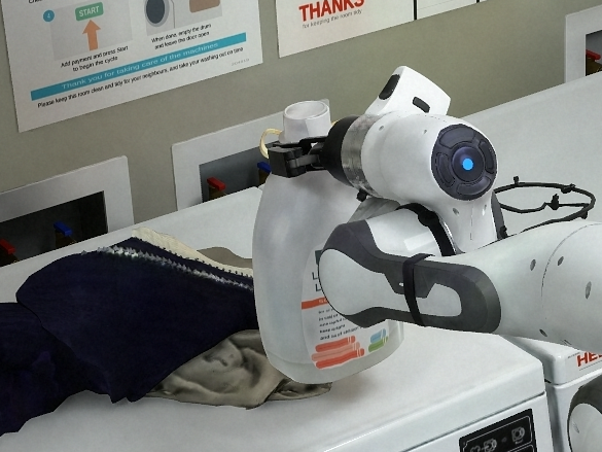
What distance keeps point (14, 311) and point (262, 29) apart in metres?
0.797

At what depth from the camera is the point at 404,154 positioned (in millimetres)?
1843

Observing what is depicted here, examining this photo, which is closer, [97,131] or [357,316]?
[357,316]

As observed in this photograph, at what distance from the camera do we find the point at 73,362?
225.2 cm

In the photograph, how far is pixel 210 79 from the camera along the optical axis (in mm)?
2877

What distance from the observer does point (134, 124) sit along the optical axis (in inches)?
111.44

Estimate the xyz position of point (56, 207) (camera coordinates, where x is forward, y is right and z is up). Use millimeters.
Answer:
(2907, -358, 27)

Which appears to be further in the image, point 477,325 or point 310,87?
point 310,87

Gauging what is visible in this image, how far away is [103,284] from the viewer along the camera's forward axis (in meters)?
2.286

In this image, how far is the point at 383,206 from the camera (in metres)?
1.983

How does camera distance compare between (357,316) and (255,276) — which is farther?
(255,276)

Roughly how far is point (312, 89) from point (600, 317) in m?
1.439

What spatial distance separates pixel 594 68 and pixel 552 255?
5.646 feet

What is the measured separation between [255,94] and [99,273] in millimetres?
704

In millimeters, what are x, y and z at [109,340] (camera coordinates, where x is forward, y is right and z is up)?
(2244, -216, -129)

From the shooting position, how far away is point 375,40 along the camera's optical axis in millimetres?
3020

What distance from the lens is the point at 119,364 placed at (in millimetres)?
2264

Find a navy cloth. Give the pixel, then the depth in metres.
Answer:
[145, 306], 2.281 metres
